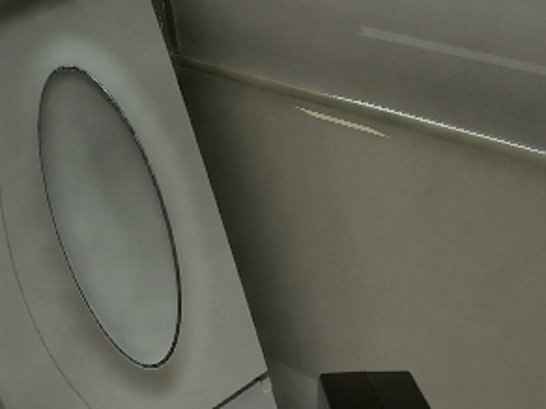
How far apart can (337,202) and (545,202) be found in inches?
2.04

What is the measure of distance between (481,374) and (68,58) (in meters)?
0.106

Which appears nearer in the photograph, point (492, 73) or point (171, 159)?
point (492, 73)

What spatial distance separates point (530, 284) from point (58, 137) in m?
0.094

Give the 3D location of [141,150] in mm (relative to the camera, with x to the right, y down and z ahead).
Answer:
(-27, -11, 247)

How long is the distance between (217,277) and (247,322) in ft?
0.046

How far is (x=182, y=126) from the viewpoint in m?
0.253

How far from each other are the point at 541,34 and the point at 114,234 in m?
0.090

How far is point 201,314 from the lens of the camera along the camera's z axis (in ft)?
0.844

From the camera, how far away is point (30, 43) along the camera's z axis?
0.742ft

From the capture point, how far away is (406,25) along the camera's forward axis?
8.94 inches

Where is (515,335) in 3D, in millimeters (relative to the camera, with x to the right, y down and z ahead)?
(47, 26, 242)

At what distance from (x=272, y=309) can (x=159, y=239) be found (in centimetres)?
5.3

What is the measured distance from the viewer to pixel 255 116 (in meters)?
0.269

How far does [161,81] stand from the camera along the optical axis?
24.9 centimetres

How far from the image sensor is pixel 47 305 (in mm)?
229

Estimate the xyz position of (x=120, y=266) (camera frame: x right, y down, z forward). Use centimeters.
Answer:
(-3.1, 1.2, 24.2)

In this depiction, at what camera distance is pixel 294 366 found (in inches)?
11.70

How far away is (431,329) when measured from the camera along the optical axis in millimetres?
258
